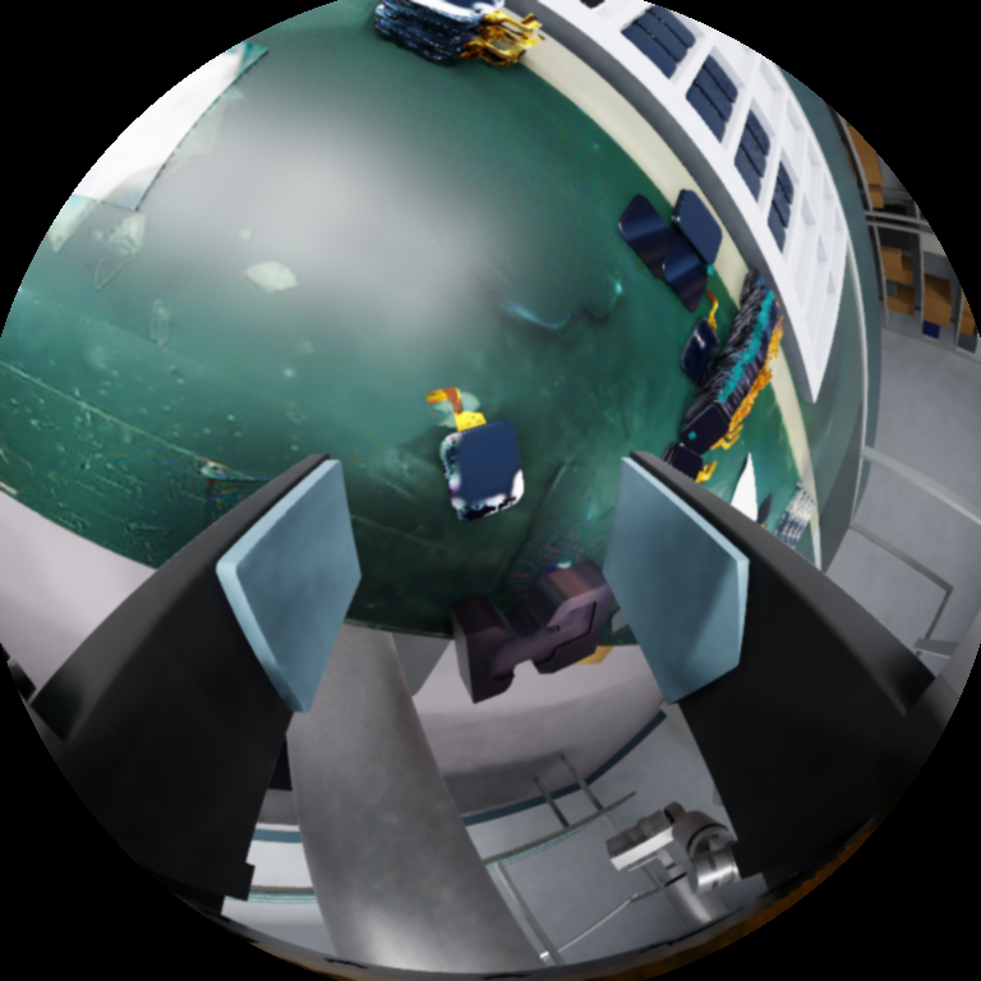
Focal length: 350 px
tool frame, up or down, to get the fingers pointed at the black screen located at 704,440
Down.
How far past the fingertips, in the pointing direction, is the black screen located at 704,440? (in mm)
Roughly 152 millimeters.
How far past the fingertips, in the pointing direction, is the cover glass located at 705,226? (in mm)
Roughly 135 millimeters.
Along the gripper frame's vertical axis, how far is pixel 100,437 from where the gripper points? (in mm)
Up by 23 millimeters.
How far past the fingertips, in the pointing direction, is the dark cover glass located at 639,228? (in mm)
Roughly 121 millimeters.
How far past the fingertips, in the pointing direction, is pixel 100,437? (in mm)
Roughly 29 millimeters.
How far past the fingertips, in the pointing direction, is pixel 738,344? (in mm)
Roughly 150 millimeters.
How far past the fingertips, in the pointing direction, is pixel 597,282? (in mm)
Roughly 114 millimeters.
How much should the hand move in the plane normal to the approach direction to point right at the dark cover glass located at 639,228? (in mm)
Right by 89 millimeters, up by 111 millimeters.
